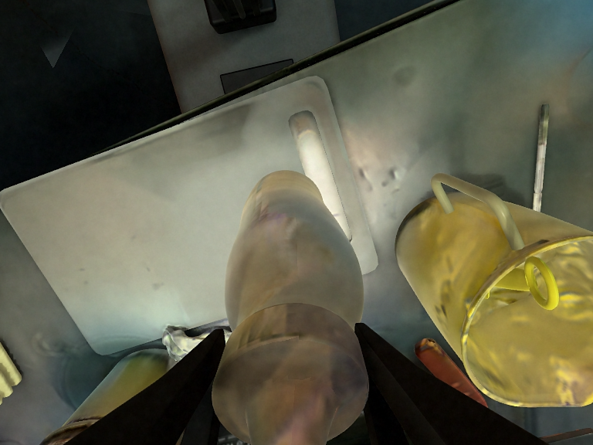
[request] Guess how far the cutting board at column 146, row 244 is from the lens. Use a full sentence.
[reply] Along the camera's viewing axis, the cutting board at column 146, row 244 is 32.0 cm out.
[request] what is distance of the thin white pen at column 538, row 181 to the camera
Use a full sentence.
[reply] From where the picture was taken, the thin white pen at column 538, row 181 is about 31.8 cm away.
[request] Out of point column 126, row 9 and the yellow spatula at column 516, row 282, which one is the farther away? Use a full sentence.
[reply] As for point column 126, row 9 and the yellow spatula at column 516, row 282, the farther away is point column 126, row 9.
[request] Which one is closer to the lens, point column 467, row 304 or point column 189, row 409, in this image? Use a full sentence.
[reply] Between point column 467, row 304 and point column 189, row 409, the one more in the foreground is point column 189, row 409.
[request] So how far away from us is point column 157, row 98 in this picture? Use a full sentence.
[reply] The scene depth at point column 157, row 98 is 105.0 cm.
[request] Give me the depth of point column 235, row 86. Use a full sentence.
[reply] The range from the camera to point column 235, row 86 is 86.0 cm.
